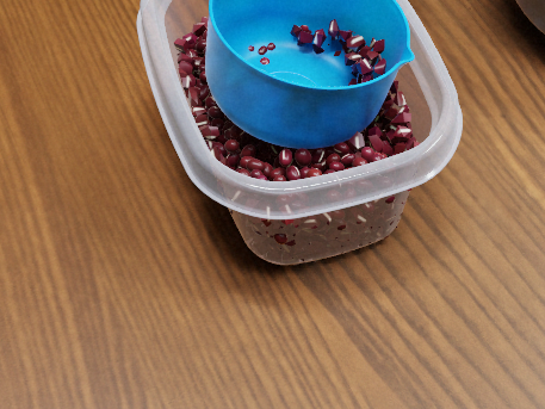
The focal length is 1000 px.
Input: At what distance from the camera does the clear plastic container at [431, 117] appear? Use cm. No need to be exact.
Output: About 42cm
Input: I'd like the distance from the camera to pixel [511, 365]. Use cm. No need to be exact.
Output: About 41cm
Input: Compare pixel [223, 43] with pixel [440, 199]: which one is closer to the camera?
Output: Pixel [223, 43]
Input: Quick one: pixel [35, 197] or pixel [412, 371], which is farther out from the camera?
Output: Pixel [35, 197]
